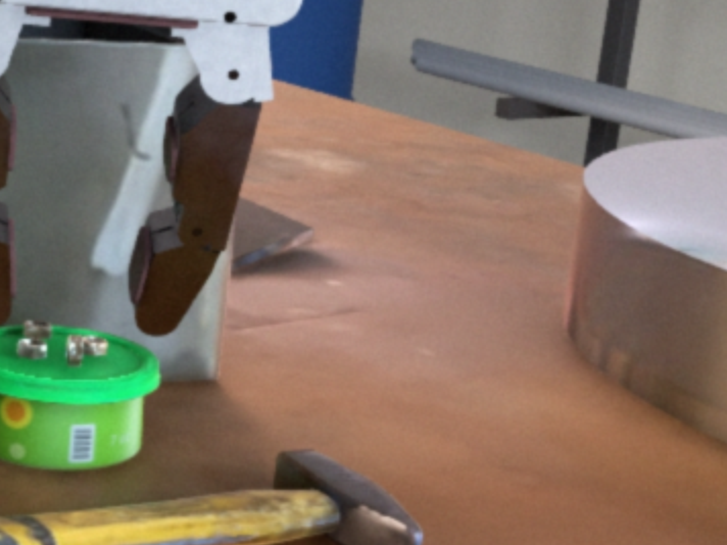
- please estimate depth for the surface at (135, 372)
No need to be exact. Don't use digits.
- Ninety-five centimetres.
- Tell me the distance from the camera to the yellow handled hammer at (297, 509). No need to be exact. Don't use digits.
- Eighty-seven centimetres.
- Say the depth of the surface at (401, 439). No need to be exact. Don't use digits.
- One hundred four centimetres.
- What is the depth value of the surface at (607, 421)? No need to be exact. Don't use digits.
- One hundred eleven centimetres.
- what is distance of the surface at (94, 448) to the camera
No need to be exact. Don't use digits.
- Ninety-four centimetres.
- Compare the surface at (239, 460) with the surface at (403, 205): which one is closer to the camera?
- The surface at (239, 460).
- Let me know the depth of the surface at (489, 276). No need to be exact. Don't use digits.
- One hundred forty-one centimetres.
